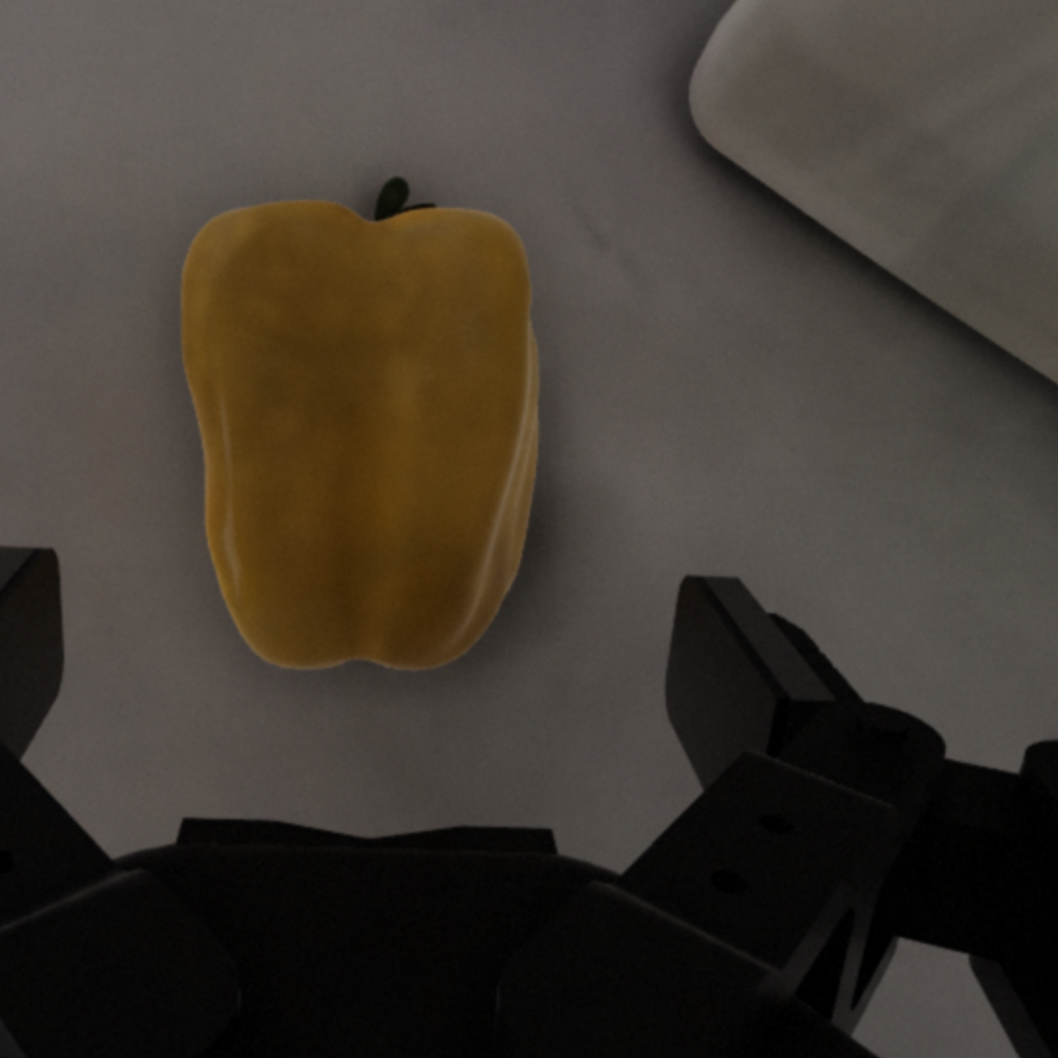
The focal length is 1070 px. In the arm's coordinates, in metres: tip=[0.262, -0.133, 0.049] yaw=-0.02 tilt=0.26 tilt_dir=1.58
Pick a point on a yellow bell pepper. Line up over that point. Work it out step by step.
Yellow bell pepper: at (336, 511)
Where the gripper would land: (373, 571)
Gap right in the image ≈ -0.006 m
Gap up in the image ≈ 0.011 m
Image right, in the arm's axes = (cos(yaw), sin(yaw)) = (cos(-0.02), sin(-0.02)) = (1.000, -0.020)
Image up, in the arm's axes = (-sin(yaw), cos(yaw)) = (0.020, 1.000)
Move = gap right × image right + gap up × image up = -0.006 × (1.000, -0.020) + 0.011 × (0.020, 1.000) = (-0.006, 0.011) m
New position = tip + move = (0.262, -0.133) + (-0.006, 0.011) = (0.256, -0.122) m
Length of the move = √((-0.006)² + 0.011²) = 0.013 m
Already lined up (within 0.02 m)? 0.013 < 0.02, so yes
